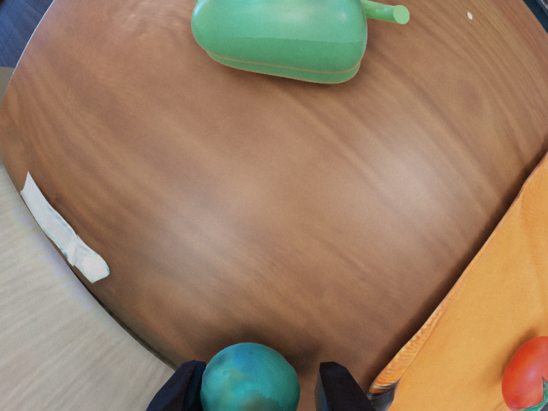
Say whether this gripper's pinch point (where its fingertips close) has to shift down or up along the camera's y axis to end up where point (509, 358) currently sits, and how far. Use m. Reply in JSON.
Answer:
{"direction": "down", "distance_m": 0.032}

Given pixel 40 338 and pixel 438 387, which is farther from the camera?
pixel 438 387

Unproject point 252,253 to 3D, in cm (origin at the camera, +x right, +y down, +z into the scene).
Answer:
(-0.9, 2.1, 10.5)

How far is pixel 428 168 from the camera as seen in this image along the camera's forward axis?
0.093 m

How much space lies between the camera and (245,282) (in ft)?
0.353

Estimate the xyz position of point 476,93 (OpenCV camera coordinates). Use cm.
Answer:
(9.7, -5.4, 8.4)

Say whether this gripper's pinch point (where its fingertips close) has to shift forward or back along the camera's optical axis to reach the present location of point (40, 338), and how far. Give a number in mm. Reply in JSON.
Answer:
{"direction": "back", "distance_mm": 28}

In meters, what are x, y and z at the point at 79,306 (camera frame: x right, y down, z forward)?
(-0.114, 0.059, 0.107)

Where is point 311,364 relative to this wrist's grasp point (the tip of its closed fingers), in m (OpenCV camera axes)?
(0.026, -0.001, 0.012)

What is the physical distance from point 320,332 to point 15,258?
7.14 inches

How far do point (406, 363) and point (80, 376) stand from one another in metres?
0.166

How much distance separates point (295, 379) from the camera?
0.089 metres

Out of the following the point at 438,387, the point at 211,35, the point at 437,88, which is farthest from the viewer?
the point at 438,387

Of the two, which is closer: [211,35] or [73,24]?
[211,35]

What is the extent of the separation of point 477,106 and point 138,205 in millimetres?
169

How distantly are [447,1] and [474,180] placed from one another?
0.095 metres

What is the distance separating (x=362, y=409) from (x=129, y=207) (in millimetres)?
133

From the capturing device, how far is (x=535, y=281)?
0.093 metres

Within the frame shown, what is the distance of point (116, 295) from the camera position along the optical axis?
117 mm

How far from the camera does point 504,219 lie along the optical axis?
0.085m

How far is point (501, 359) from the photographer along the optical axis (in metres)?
0.104

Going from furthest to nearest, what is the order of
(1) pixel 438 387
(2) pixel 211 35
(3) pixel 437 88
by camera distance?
(1) pixel 438 387 → (3) pixel 437 88 → (2) pixel 211 35

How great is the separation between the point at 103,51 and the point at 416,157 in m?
0.163

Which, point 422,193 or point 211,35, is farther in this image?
point 422,193

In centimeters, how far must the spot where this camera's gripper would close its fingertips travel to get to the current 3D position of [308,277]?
5.9

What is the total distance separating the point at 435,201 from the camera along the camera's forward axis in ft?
0.310

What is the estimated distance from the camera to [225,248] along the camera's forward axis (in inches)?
4.15
